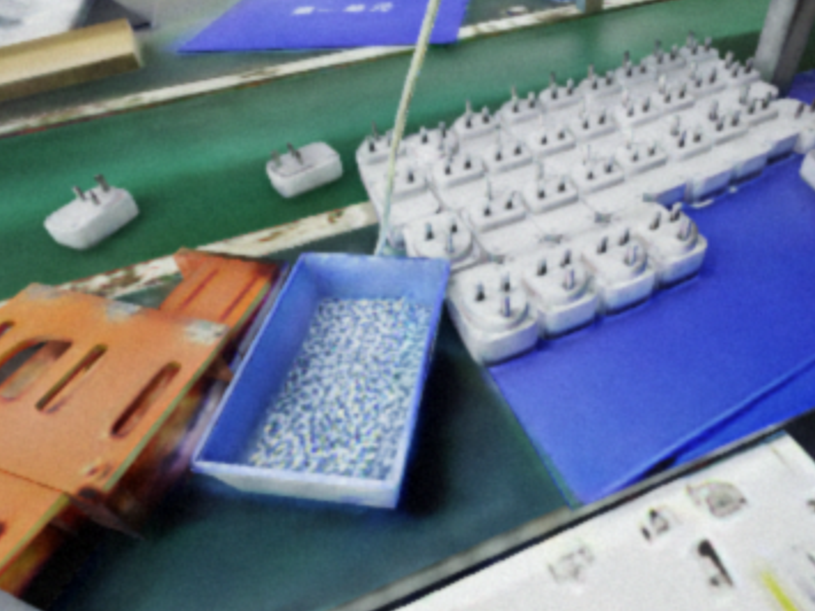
The object referred to as the blue bin at (329, 272) is roughly 193 millimeters long.
Measured from the camera, the closer of the orange fixture plates at (72, 426) and the white electrical adapter at (781, 129) is the orange fixture plates.
distance from the orange fixture plates at (72, 426) to the white electrical adapter at (781, 129) is roughly 690 millimeters
The blue bin at (329, 272) lies at roughly 470 millimeters from the camera.
